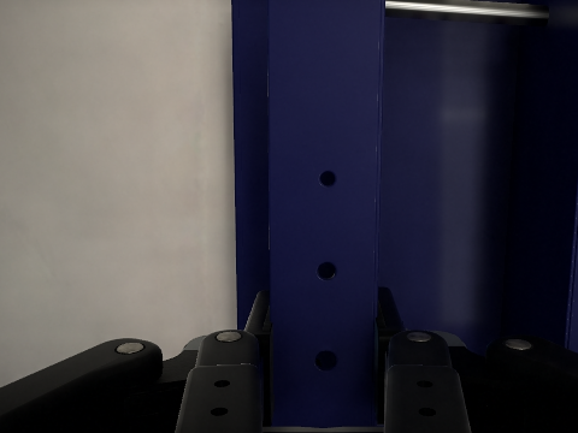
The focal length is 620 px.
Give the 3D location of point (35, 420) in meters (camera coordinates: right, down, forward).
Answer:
(-0.040, 0.032, 0.101)

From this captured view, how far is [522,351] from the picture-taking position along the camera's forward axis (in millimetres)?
115

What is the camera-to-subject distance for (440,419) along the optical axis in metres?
0.09

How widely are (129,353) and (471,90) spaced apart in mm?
120

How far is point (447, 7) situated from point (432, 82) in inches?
1.18

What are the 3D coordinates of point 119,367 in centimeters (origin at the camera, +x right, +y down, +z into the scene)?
(-3.1, 2.7, 11.5)

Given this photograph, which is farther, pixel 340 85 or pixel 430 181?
pixel 430 181

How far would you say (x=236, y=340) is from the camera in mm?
125

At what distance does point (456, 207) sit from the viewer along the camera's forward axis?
18.6 cm

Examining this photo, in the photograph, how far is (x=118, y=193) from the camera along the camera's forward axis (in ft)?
0.75

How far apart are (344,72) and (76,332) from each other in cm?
16.0

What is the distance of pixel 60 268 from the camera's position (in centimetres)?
23.6

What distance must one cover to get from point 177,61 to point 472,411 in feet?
0.51

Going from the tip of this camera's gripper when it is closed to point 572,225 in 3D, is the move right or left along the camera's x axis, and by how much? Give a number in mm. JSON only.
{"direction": "right", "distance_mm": 54}

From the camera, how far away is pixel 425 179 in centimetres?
18.5

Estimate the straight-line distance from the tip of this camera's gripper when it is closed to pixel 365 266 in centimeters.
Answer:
3.8

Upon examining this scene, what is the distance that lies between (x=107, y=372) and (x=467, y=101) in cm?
12.4

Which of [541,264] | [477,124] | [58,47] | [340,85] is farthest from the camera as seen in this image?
[58,47]

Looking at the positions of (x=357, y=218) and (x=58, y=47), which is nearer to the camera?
(x=357, y=218)

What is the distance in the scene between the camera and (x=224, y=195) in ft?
0.75

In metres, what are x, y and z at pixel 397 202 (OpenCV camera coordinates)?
(0.033, -0.004, 0.187)

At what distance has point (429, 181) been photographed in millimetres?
185

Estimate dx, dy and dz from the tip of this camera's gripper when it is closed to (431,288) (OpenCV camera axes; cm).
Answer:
(3.4, -0.8, 1.9)

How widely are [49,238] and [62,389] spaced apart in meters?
0.14

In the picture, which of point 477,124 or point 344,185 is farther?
point 477,124

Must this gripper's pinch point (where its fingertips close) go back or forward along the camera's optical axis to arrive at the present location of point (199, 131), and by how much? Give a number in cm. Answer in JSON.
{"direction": "forward", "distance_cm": 5.1}

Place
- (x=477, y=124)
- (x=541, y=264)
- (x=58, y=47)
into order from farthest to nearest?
1. (x=58, y=47)
2. (x=477, y=124)
3. (x=541, y=264)
